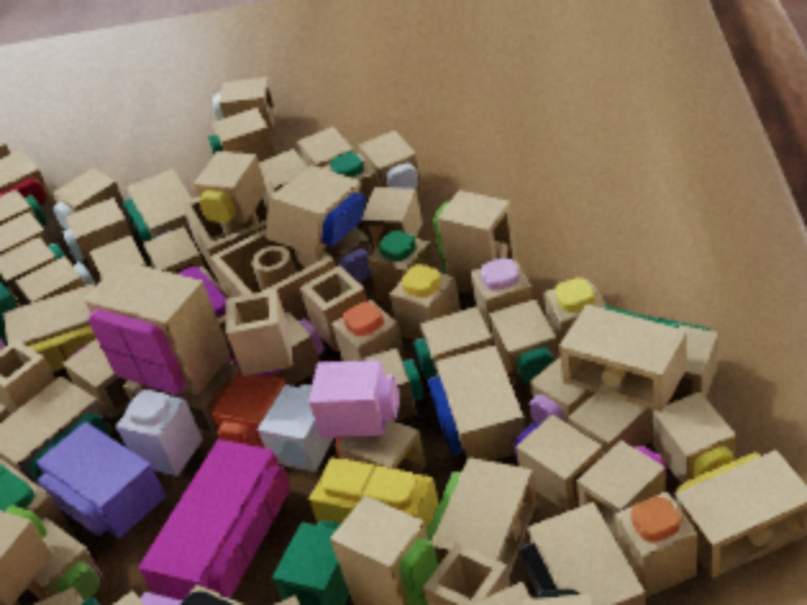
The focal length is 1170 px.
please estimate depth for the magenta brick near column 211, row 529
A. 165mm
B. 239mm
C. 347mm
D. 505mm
A. 165mm
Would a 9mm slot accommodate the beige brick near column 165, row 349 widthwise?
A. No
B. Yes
A. No
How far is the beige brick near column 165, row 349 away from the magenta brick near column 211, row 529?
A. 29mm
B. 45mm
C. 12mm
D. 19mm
A. 29mm
